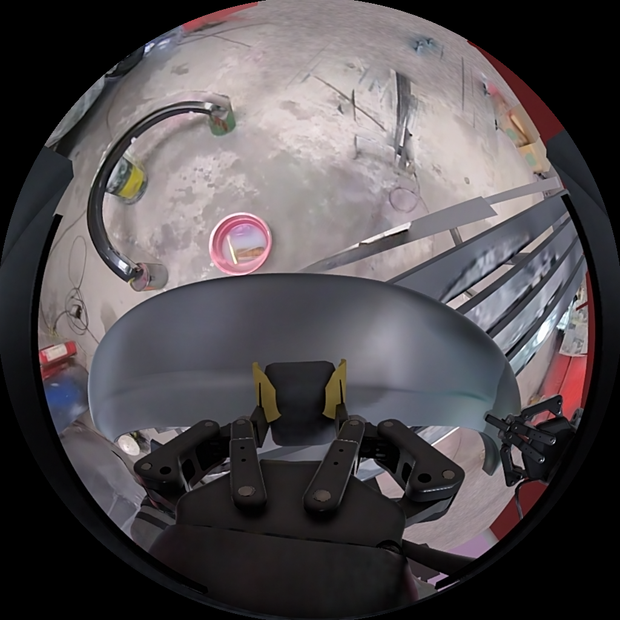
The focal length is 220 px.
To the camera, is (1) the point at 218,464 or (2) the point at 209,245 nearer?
(1) the point at 218,464

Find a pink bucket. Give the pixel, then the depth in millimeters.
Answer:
(241, 224), 950 millimeters

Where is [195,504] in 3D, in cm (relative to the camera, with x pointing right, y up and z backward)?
(-4.1, -6.9, -4.7)

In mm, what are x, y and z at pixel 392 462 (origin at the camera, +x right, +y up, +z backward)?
(46, -84, -92)

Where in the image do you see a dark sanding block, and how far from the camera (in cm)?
(306,422), 14.0 cm

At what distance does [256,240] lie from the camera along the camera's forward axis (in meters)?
0.969

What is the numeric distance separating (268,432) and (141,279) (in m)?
1.104

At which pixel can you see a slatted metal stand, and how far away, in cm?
[510, 318], 24.3 cm

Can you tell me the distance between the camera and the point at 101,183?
2.048 ft

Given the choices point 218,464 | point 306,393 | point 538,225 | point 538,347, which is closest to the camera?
point 218,464

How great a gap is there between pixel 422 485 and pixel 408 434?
0.036 m

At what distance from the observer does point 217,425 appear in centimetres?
10.2

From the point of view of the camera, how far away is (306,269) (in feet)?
1.632

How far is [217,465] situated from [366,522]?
0.300 ft

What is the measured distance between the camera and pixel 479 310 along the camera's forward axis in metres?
0.228

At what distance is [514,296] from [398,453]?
0.325 metres

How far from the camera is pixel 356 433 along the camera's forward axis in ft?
0.315

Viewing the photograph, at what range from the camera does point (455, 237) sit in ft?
3.070

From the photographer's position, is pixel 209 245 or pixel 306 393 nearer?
pixel 306 393

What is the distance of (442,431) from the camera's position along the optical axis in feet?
0.833
